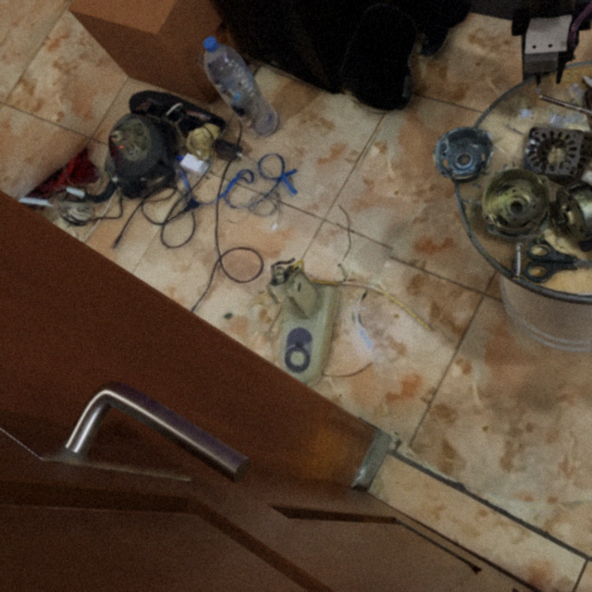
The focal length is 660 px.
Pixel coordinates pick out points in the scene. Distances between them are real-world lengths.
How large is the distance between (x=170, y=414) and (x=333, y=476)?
0.789m

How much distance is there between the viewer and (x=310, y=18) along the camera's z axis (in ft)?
4.913

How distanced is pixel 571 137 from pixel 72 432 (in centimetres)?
82.6

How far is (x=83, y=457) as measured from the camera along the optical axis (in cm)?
41.5

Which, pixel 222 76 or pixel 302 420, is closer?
pixel 302 420

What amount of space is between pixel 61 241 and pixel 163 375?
192 millimetres

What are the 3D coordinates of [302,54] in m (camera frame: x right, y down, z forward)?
(0.017, -0.597, 1.626)

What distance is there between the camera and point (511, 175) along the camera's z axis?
3.097 ft

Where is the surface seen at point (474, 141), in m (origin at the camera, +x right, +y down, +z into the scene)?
(0.278, -0.242, 1.030)

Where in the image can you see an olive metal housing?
[536, 209]

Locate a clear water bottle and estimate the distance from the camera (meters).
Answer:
[241, 92], 1.580 meters

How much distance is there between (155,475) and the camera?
481 mm

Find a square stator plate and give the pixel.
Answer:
(575, 144)

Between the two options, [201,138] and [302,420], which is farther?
[201,138]

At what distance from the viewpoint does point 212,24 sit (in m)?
1.732

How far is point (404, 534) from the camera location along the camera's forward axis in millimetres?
1034

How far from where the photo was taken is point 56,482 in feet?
1.147

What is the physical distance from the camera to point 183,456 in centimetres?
63.0

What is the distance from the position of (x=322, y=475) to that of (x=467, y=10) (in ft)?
3.958
